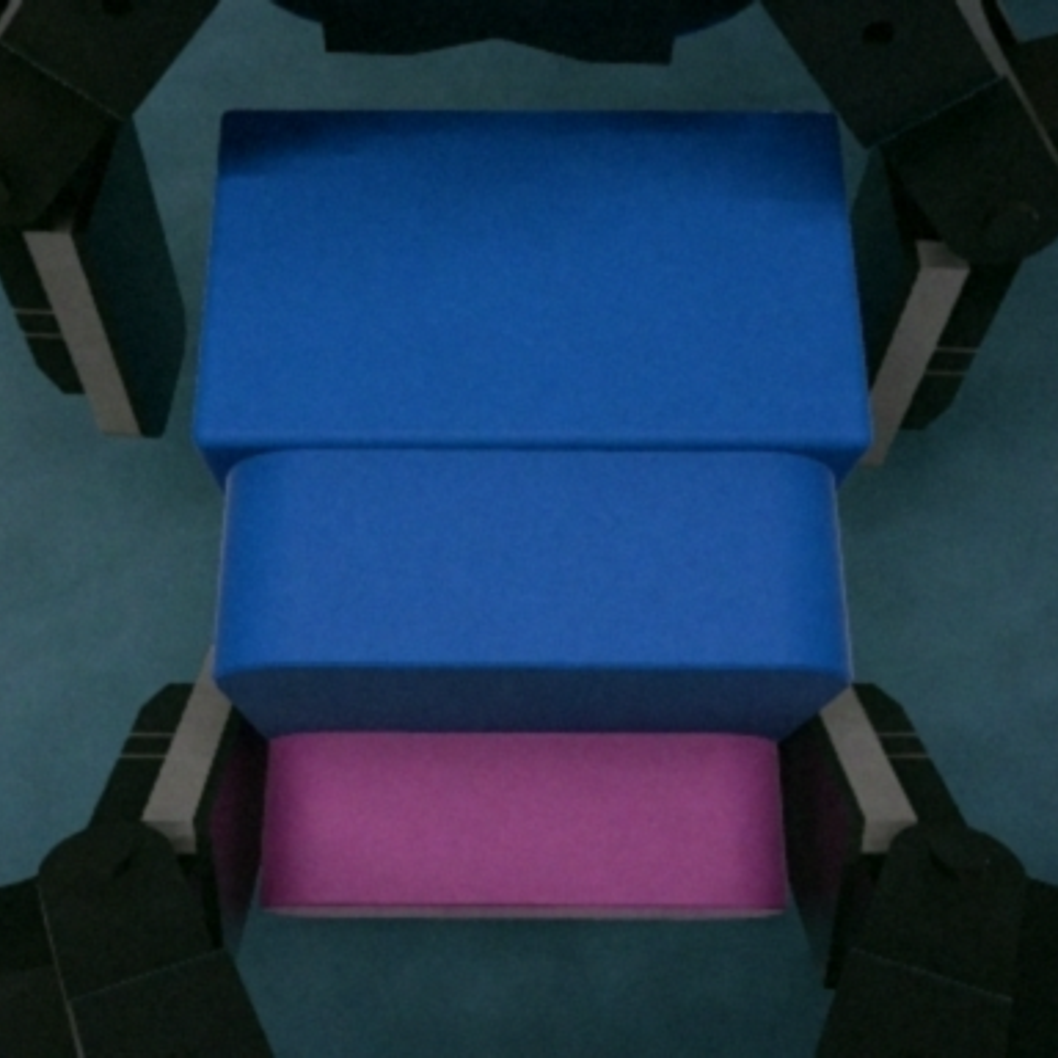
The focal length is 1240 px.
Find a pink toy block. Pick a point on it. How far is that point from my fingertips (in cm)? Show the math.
Where the fingertips would meet: at (519, 711), depth ≈ 15.7 cm
Pink toy block: at (516, 792), depth ≈ 13.4 cm
Forward = object depth - fingertip depth = 13.4 - 15.7 = -2.3 cm
Right of the fingertips ≈ -0.1 cm
Down from the fingertips ≈ 0.5 cm
Distance = √(forward² + right² + down²) = √((-2.3)² + (-0.1)² + 0.5²) = 2.4 cm
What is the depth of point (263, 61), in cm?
23.8
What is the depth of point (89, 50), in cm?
10.4
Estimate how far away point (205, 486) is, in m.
0.208
